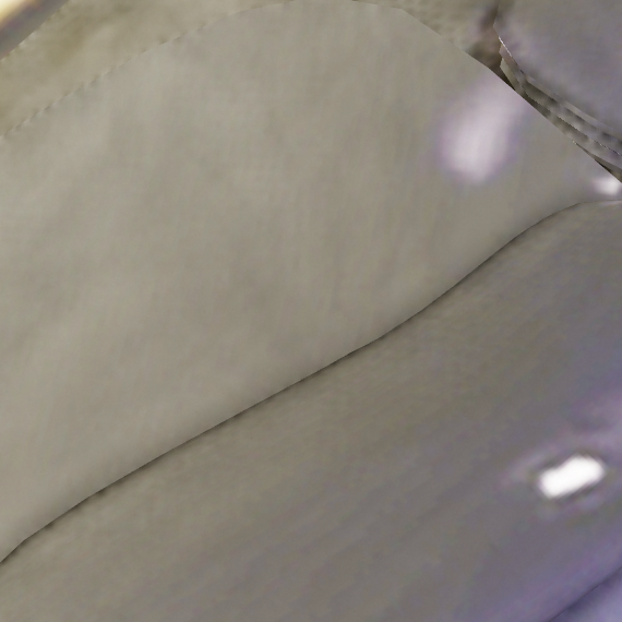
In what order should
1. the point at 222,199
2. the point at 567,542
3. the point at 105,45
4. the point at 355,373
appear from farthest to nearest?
the point at 105,45, the point at 222,199, the point at 355,373, the point at 567,542

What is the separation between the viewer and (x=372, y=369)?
2.598 feet

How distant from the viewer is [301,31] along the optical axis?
0.880 metres

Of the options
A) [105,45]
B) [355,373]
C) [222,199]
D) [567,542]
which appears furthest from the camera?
[105,45]

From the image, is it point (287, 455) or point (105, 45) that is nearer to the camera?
point (287, 455)

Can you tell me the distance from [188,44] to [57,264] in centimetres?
8.7

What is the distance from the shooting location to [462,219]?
2.723 feet

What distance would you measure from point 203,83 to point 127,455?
132mm

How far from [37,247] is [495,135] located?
0.459 ft

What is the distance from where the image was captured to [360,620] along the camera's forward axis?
734mm

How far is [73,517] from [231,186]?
0.125 m

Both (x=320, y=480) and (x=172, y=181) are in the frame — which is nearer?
(x=320, y=480)

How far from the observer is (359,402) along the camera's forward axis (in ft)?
2.564

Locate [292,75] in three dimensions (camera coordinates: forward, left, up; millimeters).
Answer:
(872, 5, 71)

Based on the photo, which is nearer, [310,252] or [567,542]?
[567,542]

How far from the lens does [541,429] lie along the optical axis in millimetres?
760

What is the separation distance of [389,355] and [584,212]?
7.1 cm

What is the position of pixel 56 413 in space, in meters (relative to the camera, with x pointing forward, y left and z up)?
(0.820, 0.073, -0.029)

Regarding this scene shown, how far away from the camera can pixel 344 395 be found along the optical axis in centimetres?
78.6

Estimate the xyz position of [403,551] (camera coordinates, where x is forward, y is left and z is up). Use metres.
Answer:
(0.743, -0.024, -0.062)

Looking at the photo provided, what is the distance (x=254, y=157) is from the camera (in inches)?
33.81

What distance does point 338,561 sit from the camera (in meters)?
0.743

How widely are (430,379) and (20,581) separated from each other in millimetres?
123
